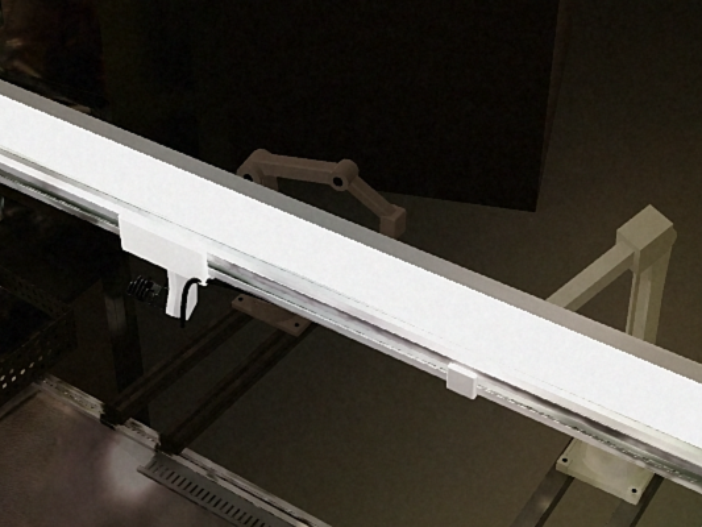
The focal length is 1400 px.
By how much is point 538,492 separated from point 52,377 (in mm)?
782

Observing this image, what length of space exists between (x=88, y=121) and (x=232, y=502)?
835 mm

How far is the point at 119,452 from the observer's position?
2.101m

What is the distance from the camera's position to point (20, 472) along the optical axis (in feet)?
6.784

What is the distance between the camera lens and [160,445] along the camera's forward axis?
2.102 meters

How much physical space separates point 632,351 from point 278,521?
996mm

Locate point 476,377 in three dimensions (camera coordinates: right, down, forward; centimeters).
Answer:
(10.8, 9.8, 120.4)

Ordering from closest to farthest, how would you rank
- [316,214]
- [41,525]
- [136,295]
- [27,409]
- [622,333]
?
[622,333] → [316,214] → [136,295] → [41,525] → [27,409]

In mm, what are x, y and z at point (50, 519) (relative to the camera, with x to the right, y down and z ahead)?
(-431, 368, 2000)

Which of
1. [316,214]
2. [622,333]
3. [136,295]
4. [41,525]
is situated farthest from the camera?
[41,525]

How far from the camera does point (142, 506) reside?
2022 mm

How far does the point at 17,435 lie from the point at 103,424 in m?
0.130

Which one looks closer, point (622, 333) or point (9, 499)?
point (622, 333)

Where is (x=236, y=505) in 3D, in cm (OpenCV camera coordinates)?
(-16.6, 35.0, 201.8)

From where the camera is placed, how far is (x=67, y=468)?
207.5 centimetres

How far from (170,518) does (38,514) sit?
0.625 ft

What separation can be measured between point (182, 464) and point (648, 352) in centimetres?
111.0

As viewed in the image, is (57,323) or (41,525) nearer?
(41,525)

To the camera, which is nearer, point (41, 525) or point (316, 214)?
point (316, 214)

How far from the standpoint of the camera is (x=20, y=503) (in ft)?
6.632

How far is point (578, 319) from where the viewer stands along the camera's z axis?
1134mm

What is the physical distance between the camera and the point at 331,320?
128.0cm

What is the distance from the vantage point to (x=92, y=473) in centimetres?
206.8
